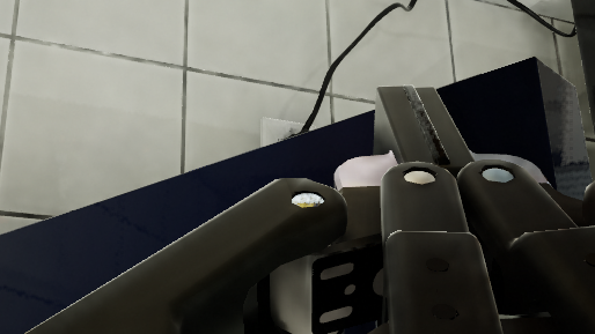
Q1. Need to align with the spot at pixel (x=9, y=235): what's my horizontal and vertical correction? Answer in m. Format: JSON Count right and up as positive.
A1. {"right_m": -0.115, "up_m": -0.080}

Q2. Which direction, left or right, aligns the end effector with the spot at pixel (x=289, y=146)? Format: JSON
A2. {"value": "left"}

Q3. From this vantage point, how far off is the spot at pixel (x=9, y=235)? Answer in m. Format: JSON
A3. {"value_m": 0.286}

Q4. How much further along its pointing direction must the tool tip go to reach the level of the spot at pixel (x=289, y=146)? Answer in m. Format: JSON
A4. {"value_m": 0.029}

